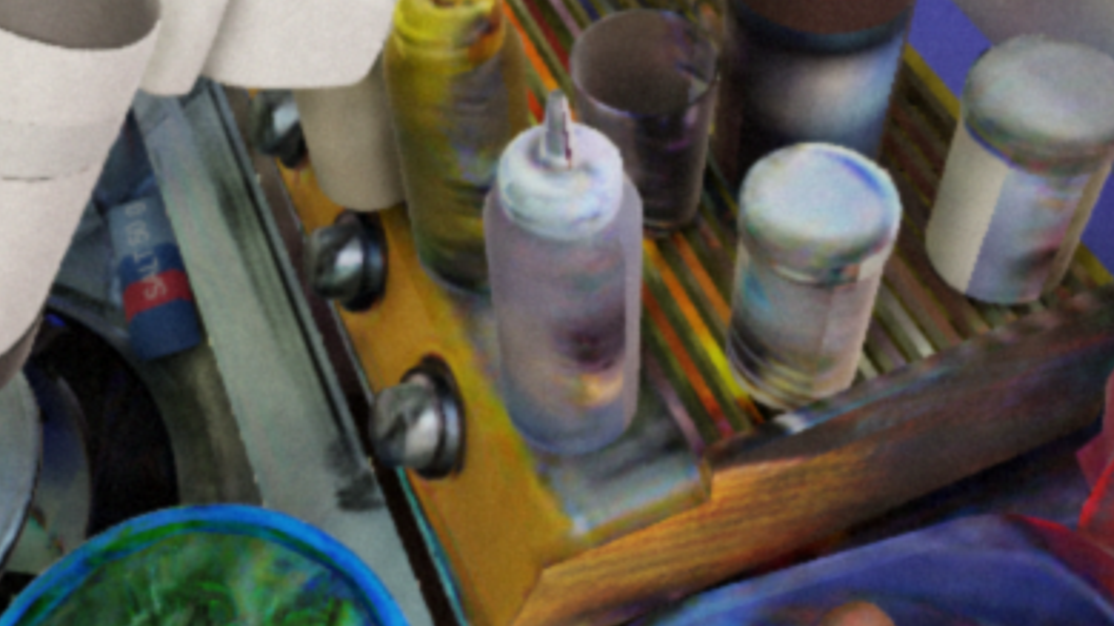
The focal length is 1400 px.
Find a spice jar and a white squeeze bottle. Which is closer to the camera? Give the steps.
Spice jar: at (784, 304), depth ≈ 58.0 cm
White squeeze bottle: at (575, 201), depth ≈ 52.2 cm
Depths: 52.2 < 58.0
Closer to the camera: white squeeze bottle
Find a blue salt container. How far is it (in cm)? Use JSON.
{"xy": [147, 238], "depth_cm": 99.5}
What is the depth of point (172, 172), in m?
0.993
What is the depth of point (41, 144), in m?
0.393
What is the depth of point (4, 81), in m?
0.376
